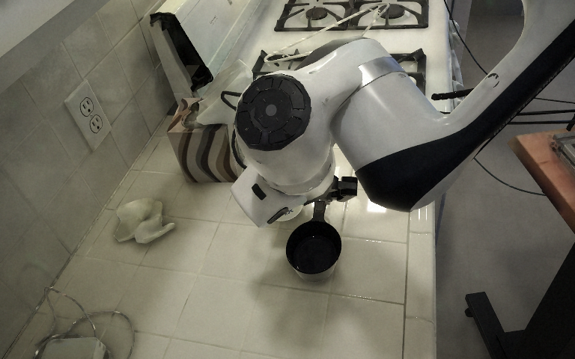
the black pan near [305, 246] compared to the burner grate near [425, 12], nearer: The black pan
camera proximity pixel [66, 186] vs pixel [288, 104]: Pixel [288, 104]
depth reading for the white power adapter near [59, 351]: 60.2cm
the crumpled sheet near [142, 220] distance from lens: 78.8cm
